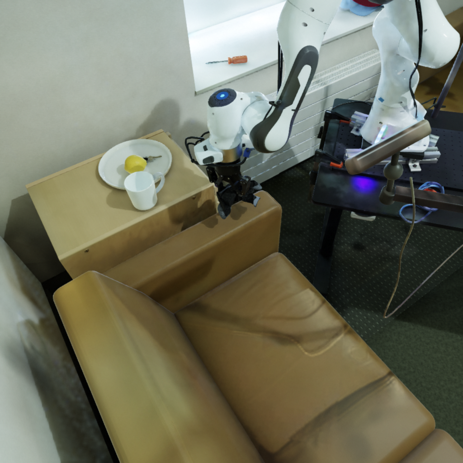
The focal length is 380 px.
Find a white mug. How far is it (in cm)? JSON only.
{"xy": [138, 185], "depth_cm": 124.1}
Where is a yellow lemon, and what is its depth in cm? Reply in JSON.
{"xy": [140, 163], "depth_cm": 129.7}
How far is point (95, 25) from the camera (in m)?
1.221
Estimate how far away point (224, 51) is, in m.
1.797
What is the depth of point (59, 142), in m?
1.405
